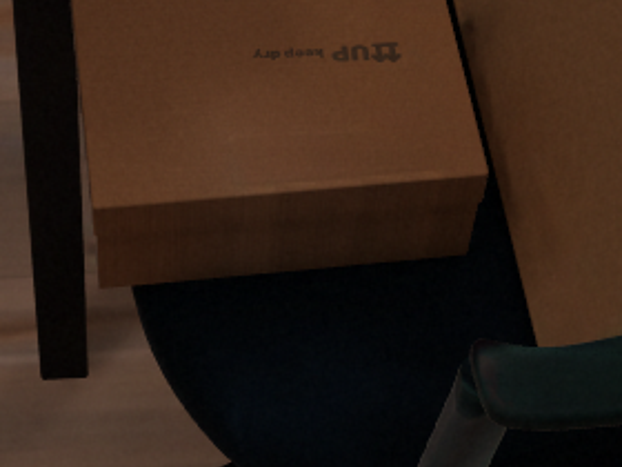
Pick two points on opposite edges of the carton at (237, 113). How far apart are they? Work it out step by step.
True size: about 22.5 cm
Edge pixels: (82, 130), (468, 90)
Size in the image = sqrt((468 - 82)^2 + (130 - 90)^2) = 388 px
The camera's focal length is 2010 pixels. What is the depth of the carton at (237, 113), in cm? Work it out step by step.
Distance = focal length * true size / size in the image = 2010 * 22.5 / 388 = 116.6 cm
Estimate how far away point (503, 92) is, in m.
1.259
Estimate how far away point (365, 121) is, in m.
1.158
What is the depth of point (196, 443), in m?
1.655
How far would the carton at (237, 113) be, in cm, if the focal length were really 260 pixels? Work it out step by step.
Distance = focal length * true size / size in the image = 260 * 22.5 / 388 = 15.1 cm
